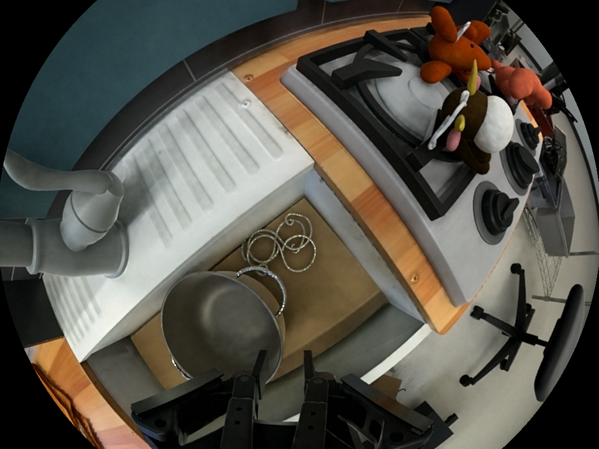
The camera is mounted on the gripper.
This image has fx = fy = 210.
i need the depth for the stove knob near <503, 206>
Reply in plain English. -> Somewhere near 0.097 meters.
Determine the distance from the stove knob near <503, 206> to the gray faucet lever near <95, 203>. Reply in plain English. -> About 0.244 meters, straight-line.
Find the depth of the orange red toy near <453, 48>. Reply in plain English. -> I'd say 0.075 meters.
